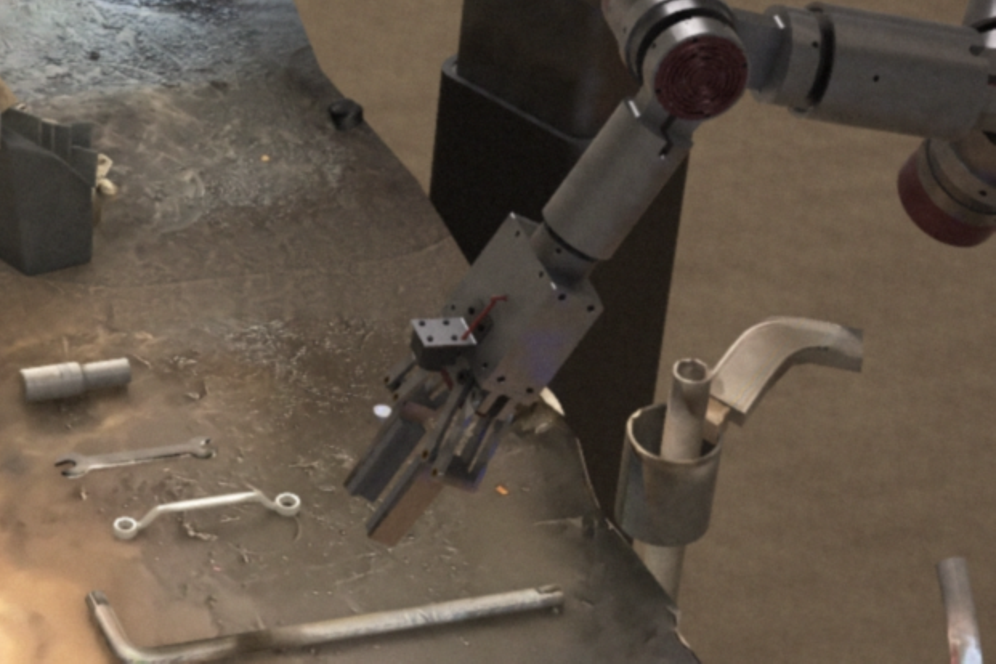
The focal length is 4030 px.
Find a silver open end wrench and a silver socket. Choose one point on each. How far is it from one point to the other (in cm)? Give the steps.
Silver open end wrench: at (191, 448), depth ~ 272.9 cm
Silver socket: at (69, 379), depth ~ 275.5 cm
Offset in the image plane ~ 9.6 cm
Depth offset = 275.5 - 272.9 = 2.6 cm
Total distance = sqrt(offset in the image plane**2 + depth offset**2) = sqrt(9.6**2 + 2.6**2) = 9.9 cm
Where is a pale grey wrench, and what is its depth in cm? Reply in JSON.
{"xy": [122, 523], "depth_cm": 265.9}
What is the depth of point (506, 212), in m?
3.259
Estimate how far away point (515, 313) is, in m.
2.443
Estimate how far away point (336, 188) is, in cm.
299.9
